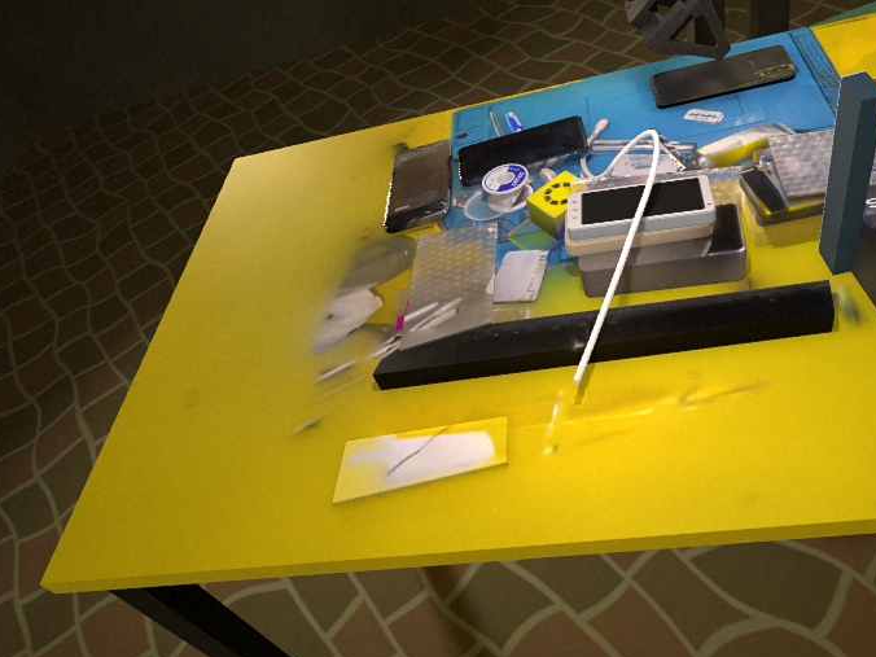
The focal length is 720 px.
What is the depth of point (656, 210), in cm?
67.0
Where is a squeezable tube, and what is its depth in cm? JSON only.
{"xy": [714, 154], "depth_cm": 76.4}
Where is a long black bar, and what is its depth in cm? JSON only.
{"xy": [760, 318], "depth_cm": 61.4}
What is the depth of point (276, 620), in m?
1.42
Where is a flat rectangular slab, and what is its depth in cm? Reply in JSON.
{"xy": [401, 469], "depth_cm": 63.4}
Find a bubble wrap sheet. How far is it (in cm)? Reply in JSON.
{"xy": [438, 284], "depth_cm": 77.1}
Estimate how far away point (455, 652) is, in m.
1.28
